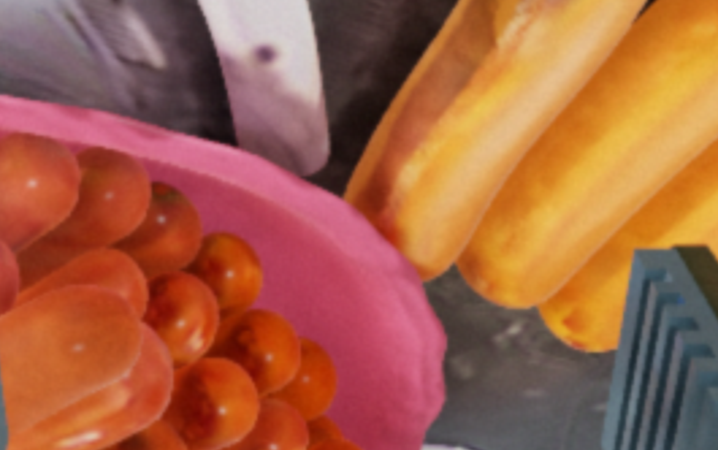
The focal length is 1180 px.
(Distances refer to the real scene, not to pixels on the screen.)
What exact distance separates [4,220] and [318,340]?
113 millimetres

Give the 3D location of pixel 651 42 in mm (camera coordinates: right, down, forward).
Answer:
(62, -39, 257)

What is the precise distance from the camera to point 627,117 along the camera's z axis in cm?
26.2

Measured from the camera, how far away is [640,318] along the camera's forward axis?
115 mm

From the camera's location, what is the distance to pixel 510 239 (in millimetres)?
289

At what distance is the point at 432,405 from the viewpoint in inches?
12.40

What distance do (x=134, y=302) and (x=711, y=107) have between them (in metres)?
0.133

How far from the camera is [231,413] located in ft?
0.920

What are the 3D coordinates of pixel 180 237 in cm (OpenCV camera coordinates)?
(-4.3, 0.3, 28.4)

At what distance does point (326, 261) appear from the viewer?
0.299 metres

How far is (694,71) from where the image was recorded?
0.252 metres

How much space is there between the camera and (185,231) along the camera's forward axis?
0.284 metres
